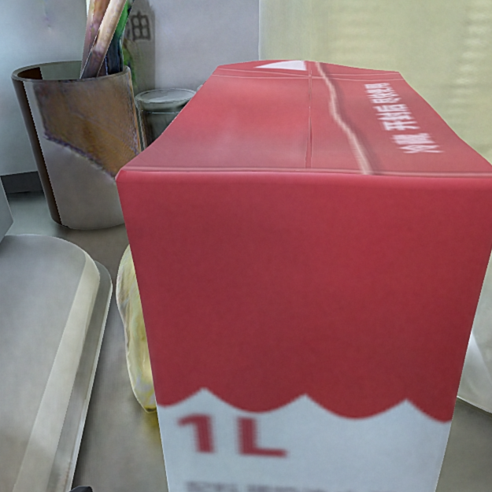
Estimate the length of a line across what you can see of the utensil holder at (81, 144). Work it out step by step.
True size ≈ 16.8 cm
Edges: (68, 61), (91, 229)
Apparent size = sqrt((91 - 68)^2 + (229 - 61)^2) = 170 px
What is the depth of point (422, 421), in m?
0.091
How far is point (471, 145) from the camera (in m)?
0.307
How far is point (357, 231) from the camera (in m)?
0.072
